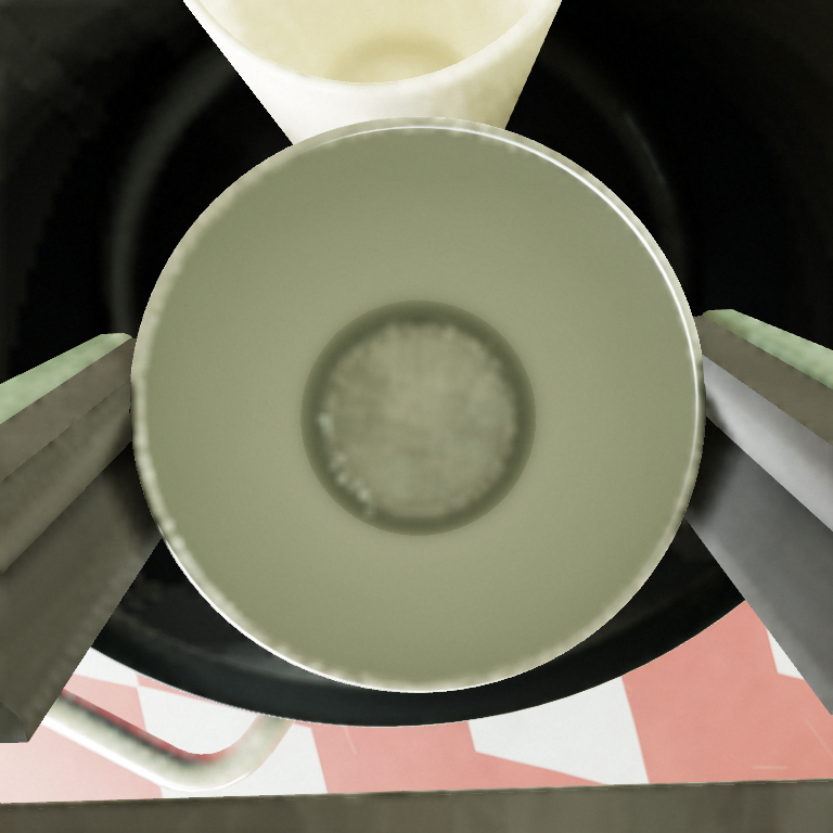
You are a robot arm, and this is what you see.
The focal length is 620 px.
**How wide should I open the fingers to get around the steel cup at pixel (x=361, y=504)? I need it in centimeters. Return JSON.**
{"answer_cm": 6.9}

**how far away is the steel cup at pixel (x=361, y=504) from the camera in this shot
I need it in centimeters. Return JSON.**
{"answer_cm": 14.3}

